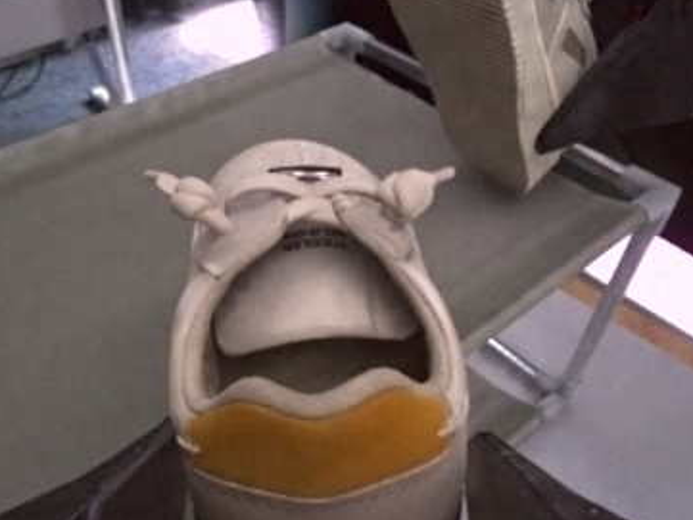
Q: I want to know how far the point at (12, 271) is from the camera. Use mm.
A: 308 millimeters
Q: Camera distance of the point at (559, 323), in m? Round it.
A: 0.57 meters
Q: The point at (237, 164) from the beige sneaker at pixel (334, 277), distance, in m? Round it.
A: 0.08 meters
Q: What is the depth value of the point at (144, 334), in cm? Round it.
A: 29 centimeters
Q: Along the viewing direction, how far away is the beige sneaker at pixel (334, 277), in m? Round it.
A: 0.15 meters
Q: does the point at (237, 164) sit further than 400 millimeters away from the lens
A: no
